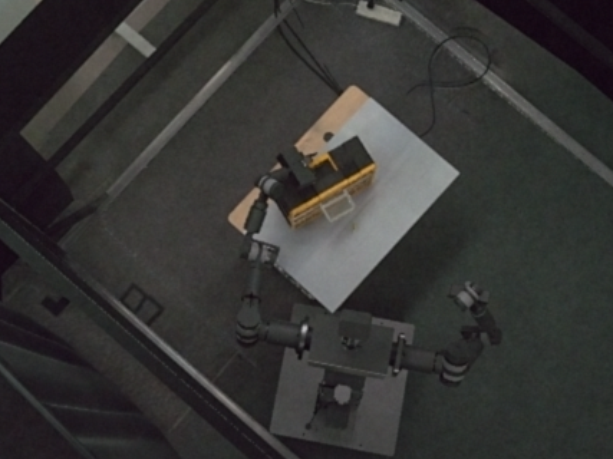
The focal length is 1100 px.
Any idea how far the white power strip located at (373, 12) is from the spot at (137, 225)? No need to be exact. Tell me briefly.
Approximately 5 ft.
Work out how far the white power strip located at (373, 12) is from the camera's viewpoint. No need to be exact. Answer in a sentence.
It's 18 ft away.
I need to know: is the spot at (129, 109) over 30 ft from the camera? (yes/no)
No
